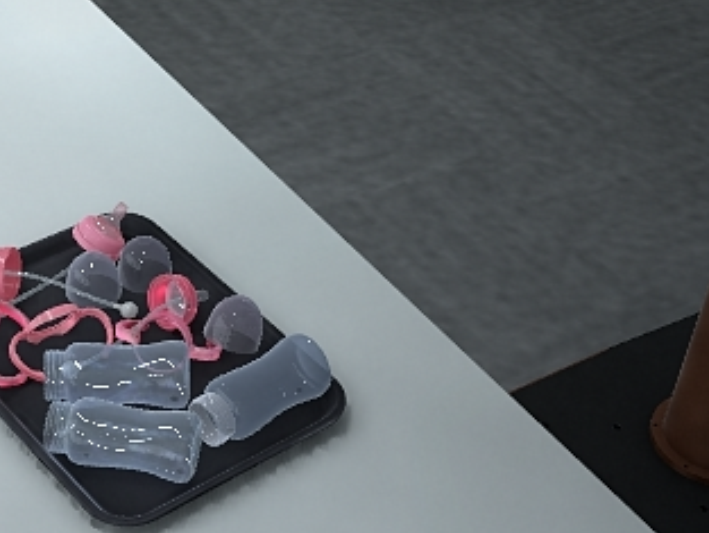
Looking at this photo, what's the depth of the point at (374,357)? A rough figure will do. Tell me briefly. Looks like 162 centimetres.
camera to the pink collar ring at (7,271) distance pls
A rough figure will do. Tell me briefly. About 162 centimetres.
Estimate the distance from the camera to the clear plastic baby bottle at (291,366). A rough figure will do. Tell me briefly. I'd estimate 150 centimetres.
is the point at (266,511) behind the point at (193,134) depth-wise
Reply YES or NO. NO
